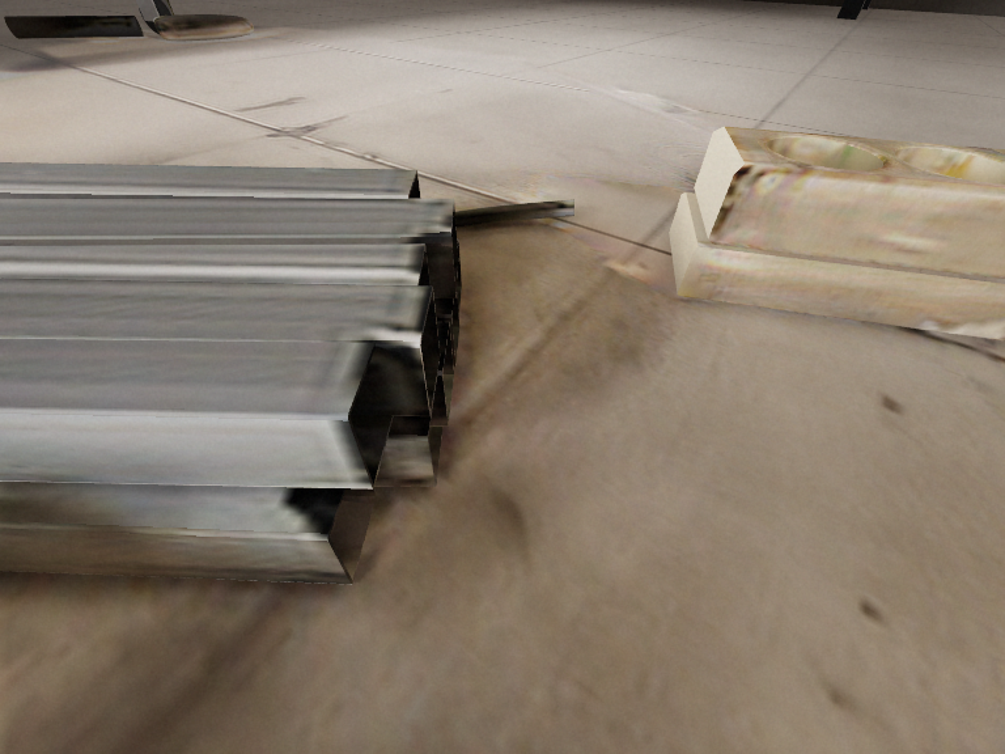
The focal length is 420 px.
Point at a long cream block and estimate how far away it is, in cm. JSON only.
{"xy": [932, 204], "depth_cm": 13.9}
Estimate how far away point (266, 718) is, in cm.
7.8
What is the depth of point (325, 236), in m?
0.117
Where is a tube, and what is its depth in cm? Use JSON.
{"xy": [187, 269], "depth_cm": 10.4}
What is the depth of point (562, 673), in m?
0.084
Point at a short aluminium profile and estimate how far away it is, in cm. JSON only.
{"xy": [177, 437], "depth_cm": 7.3}
